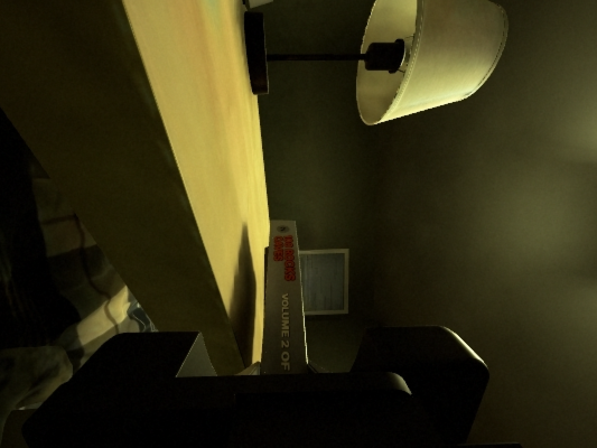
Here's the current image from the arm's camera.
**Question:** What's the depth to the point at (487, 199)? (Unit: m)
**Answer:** 1.506 meters

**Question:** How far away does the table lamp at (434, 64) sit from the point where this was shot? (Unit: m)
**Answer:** 0.351 meters

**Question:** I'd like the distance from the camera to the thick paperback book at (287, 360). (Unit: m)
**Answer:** 0.130 meters

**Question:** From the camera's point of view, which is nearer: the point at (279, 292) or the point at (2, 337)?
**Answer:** The point at (279, 292)

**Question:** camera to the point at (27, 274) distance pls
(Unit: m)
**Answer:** 0.363 meters

